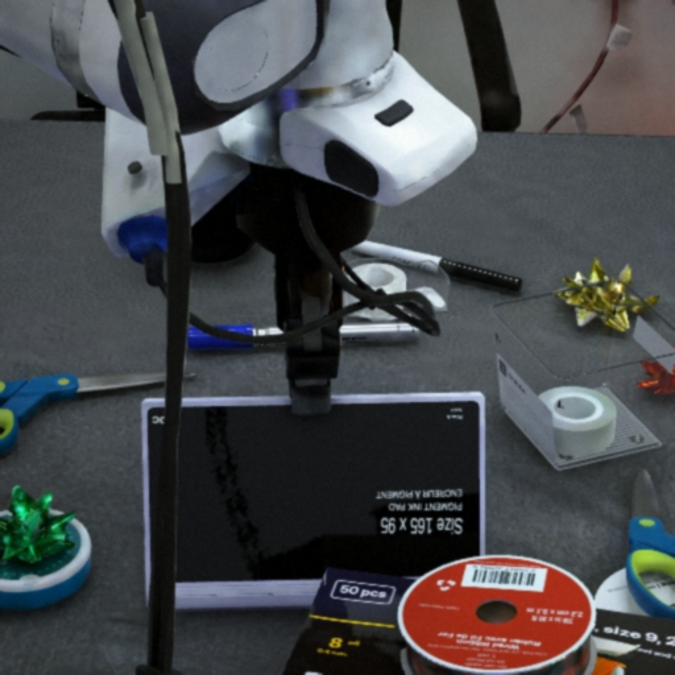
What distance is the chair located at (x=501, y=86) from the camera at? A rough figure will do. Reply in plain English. Close to 7 feet.
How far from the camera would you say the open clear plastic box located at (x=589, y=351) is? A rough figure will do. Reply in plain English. Looks like 4 feet.
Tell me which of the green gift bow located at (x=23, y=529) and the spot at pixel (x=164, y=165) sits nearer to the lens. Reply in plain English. The spot at pixel (x=164, y=165), I think.
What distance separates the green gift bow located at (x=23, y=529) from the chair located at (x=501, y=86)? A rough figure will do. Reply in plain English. Around 4 feet, point to point.
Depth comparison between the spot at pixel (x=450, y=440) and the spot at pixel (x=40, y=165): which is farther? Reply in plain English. Looks like the spot at pixel (x=40, y=165).
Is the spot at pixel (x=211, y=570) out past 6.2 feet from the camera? No.
